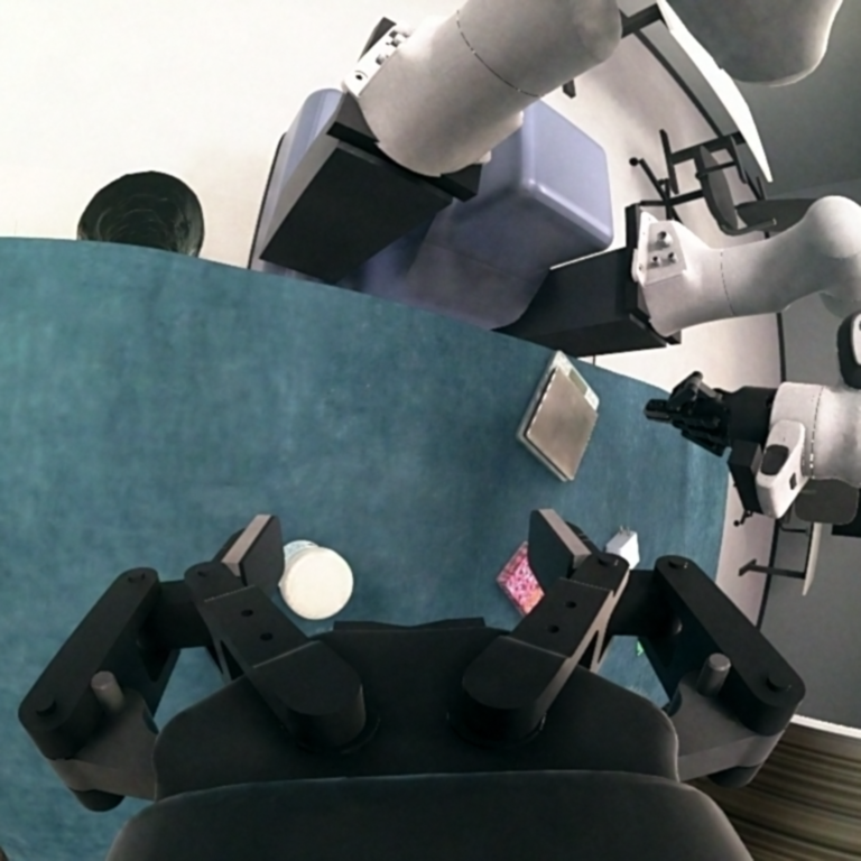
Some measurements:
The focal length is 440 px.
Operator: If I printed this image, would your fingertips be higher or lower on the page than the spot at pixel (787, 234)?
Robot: lower
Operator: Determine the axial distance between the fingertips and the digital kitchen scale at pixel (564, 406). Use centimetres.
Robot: 34.2 cm
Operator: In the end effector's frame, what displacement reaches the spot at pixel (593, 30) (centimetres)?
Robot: right: 12.8 cm, then up: 29.5 cm, then forward: 9.9 cm
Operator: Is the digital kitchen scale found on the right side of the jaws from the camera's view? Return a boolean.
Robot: true
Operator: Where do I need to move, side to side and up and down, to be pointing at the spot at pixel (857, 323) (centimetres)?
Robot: right: 40.6 cm, then up: 11.0 cm
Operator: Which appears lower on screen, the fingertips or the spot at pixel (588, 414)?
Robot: the fingertips
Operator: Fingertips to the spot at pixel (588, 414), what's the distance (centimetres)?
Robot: 43.3 cm
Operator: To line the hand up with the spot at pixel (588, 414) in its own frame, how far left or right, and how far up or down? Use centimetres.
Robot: right: 23.1 cm, then down: 2.0 cm
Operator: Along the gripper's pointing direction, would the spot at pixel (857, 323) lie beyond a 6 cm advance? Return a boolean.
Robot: true
